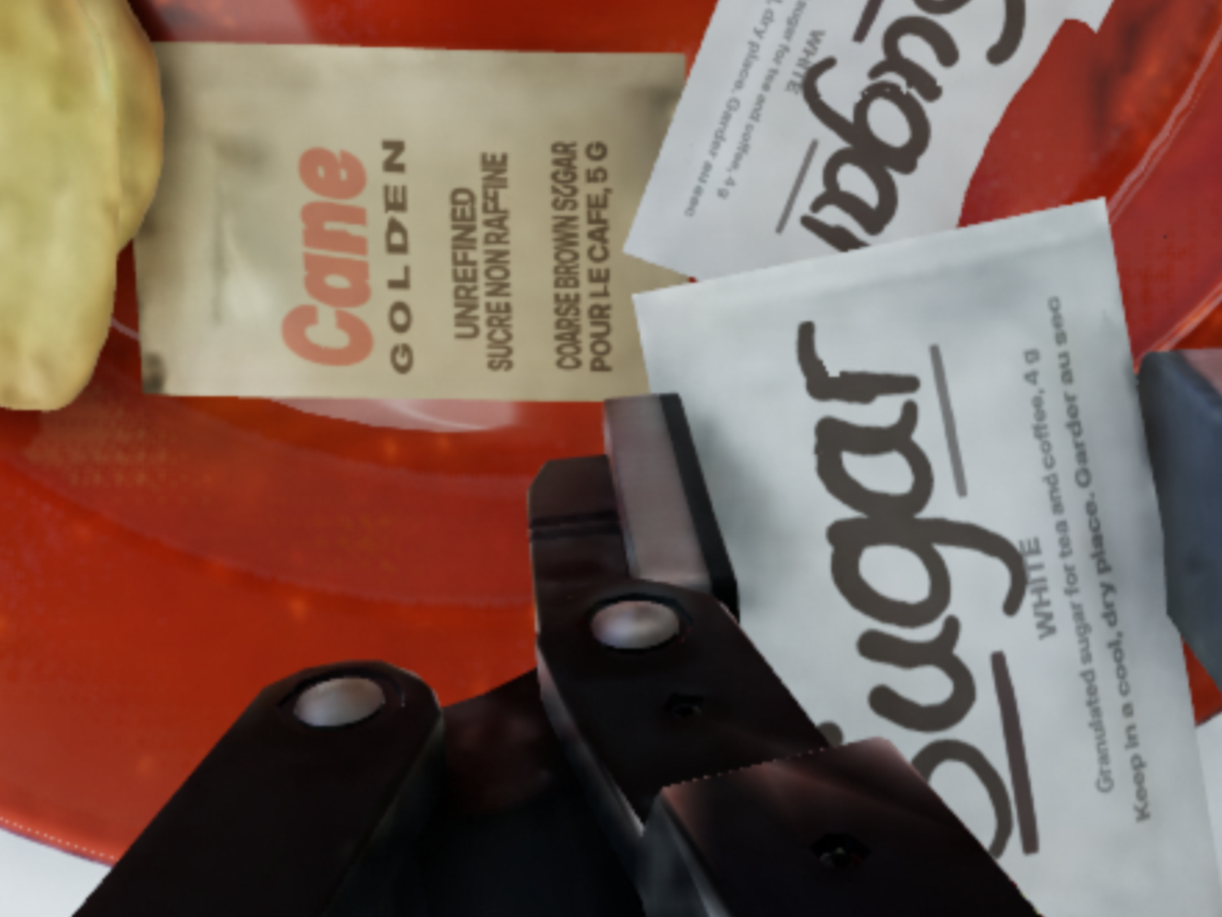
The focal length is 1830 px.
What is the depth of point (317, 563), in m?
0.20
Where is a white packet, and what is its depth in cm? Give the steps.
Pixel: (957, 6)
Opposite edges: (715, 9), (997, 121)
Size in the image = sqrt((997 - 715)^2 + (121 - 9)^2) = 303 px
Actual size ≈ 3.4 cm
Distance from the camera = focal length * actual size / size in the image = 1830 * 3.4 / 303 = 20.5 cm
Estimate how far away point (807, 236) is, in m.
0.20
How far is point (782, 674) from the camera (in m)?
0.15
